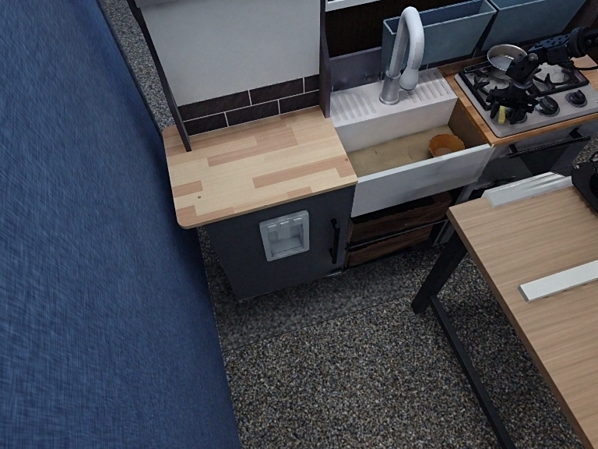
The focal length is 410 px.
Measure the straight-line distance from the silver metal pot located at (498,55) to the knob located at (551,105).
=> 192 millimeters
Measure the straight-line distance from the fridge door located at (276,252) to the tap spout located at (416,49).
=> 576 millimeters
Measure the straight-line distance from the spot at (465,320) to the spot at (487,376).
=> 167 millimeters
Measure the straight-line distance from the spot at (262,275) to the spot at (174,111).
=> 519 millimeters
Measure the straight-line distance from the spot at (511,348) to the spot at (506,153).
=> 585 millimeters
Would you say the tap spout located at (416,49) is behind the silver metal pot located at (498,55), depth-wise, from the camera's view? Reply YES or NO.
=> NO
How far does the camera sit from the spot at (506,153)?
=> 1042 millimeters
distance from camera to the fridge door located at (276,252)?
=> 1082 millimeters
